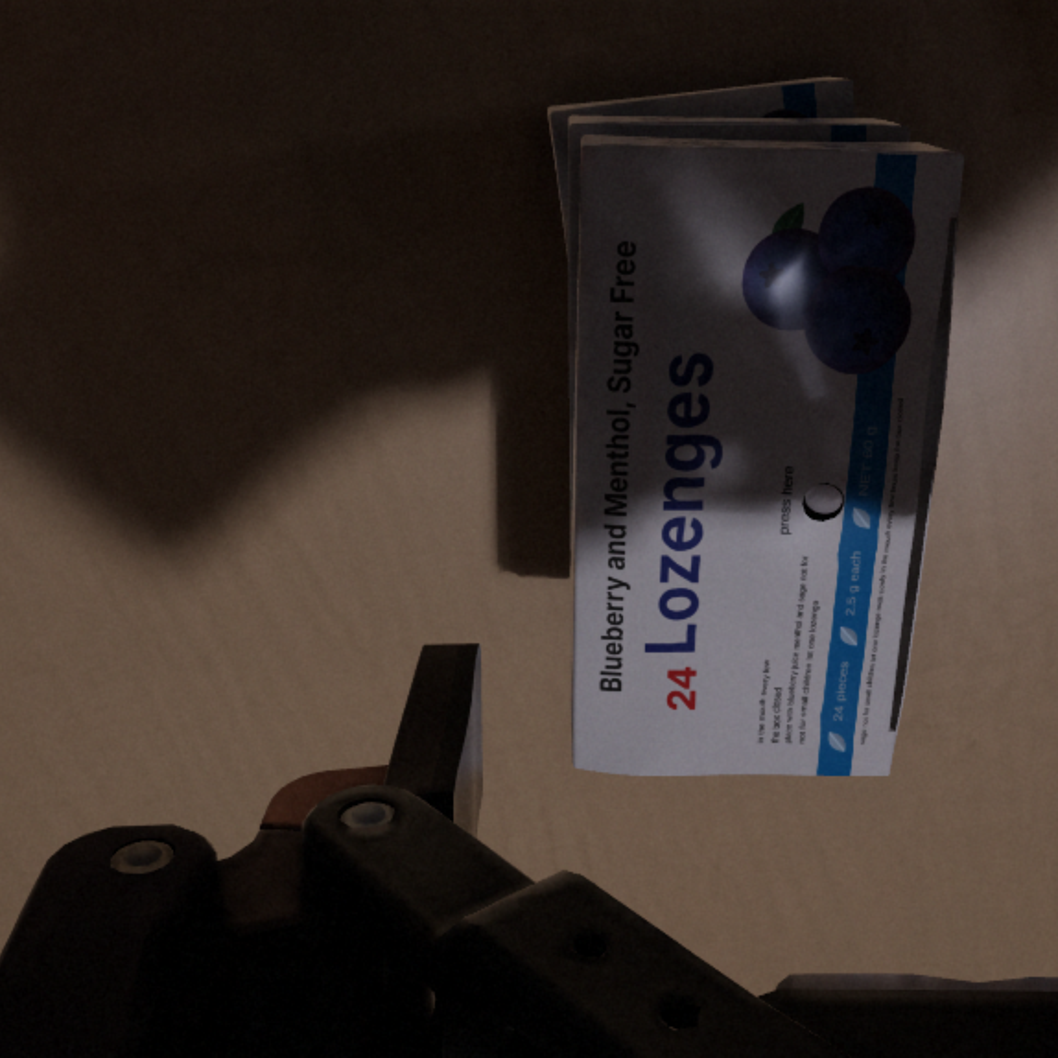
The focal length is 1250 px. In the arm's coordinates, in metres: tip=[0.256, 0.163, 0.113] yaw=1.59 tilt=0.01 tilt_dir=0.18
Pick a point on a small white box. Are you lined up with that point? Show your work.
Small white box: at (795, 544)
Where the gripper would land: (745, 511)
Offset right in the image ≈ 0.010 m
Offset up in the image ≈ -0.006 m
Image right, in the arm's axes = (cos(yaw), sin(yaw)) = (cos(1.59), sin(1.59)) = (-0.019, 1.000)
Image up, in the arm's axes = (-sin(yaw), cos(yaw)) = (-1.000, -0.019)
Move = offset right × image right + offset up × image up = 0.010 × (-0.019, 1.000) + (-0.006) × (-1.000, -0.019) = (0.006, 0.010) m
New position = tip + move = (0.256, 0.163) + (0.006, 0.010) = (0.262, 0.173) m
Length of the move = √(0.006² + 0.010²) = 0.012 m
Lined up (within 0.02 m)? 0.012 < 0.02, so yes
